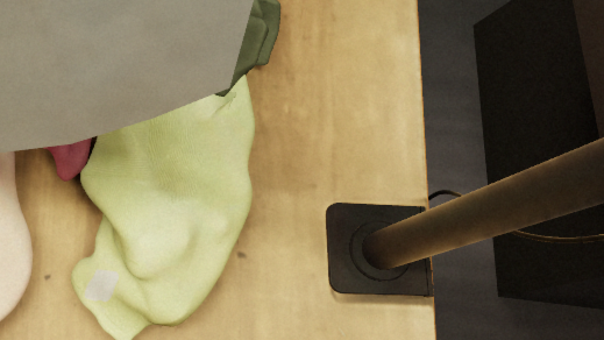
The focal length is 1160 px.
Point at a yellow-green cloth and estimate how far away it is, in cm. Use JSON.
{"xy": [172, 257], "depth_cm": 80.0}
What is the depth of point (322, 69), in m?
0.93
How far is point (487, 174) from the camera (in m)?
1.88
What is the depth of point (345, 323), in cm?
87.1
